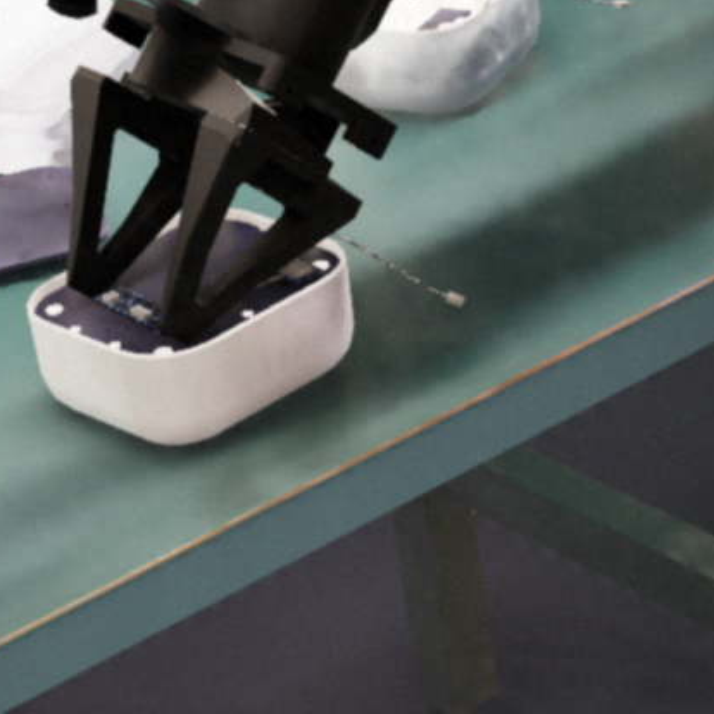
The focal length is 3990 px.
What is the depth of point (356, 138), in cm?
138.6
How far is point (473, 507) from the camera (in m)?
2.563
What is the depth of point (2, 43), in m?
1.636
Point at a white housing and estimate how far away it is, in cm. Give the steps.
Position in the image: (268, 364)
Edge pixels: (40, 368), (353, 328)
Size in pixels = sqrt((353 - 40)^2 + (368 - 328)^2) = 316 px
Physical size ≈ 11.3 cm
Depth = focal length * physical size / size in pixels = 3990 * 11.3 / 316 = 142.7 cm
